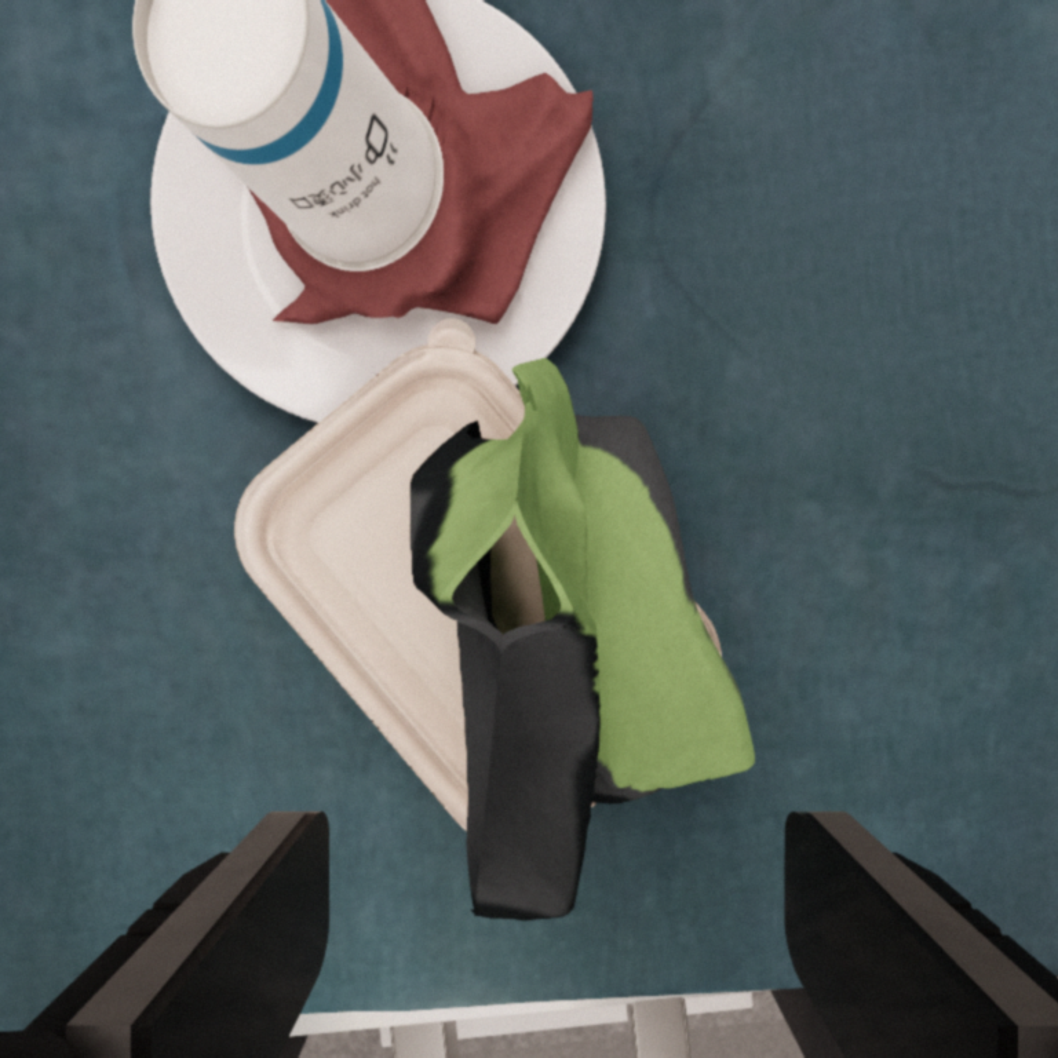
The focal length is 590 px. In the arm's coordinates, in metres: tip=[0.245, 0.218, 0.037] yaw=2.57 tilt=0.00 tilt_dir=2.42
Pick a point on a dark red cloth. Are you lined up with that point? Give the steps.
Dark red cloth: pixel (503, 143)
Going straight down, the gripper lands at: (545, 714)
Error right in the image: about -0.015 m
Error up in the image: about 0.212 m
Image right, in the arm's axes = (cos(yaw), sin(yaw)) = (cos(2.57), sin(2.57)) = (-0.841, 0.541)
Image up, in the arm's axes = (-sin(yaw), cos(yaw)) = (-0.541, -0.841)
Move = error right * image right + error up * image up = -0.015 * (-0.841, 0.541) + 0.212 * (-0.541, -0.841) = (-0.102, -0.186) m
Goal = tip + move = (0.245, 0.218) + (-0.102, -0.186) = (0.143, 0.032) m
Length of the move = sqrt((-0.102)^2 + (-0.186)^2) = 0.212 m
Lined up (within 0.02 m)? 0.212 >= 0.02, so no
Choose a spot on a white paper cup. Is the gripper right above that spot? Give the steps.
White paper cup: pixel (212, 55)
Going straight down, the gripper lands at: (545, 714)
Error right in the image: about -0.091 m
Error up in the image: about 0.178 m
Image right, in the arm's axes = (cos(yaw), sin(yaw)) = (cos(2.57), sin(2.57)) = (-0.841, 0.541)
Image up, in the arm's axes = (-sin(yaw), cos(yaw)) = (-0.541, -0.841)
Move = error right * image right + error up * image up = -0.091 * (-0.841, 0.541) + 0.178 * (-0.541, -0.841) = (-0.020, -0.199) m
Goal = tip + move = (0.245, 0.218) + (-0.020, -0.199) = (0.225, 0.019) m
Length of the move = sqrt((-0.020)^2 + (-0.199)^2) = 0.200 m
Lined up (within 0.02 m)? 0.200 >= 0.02, so no
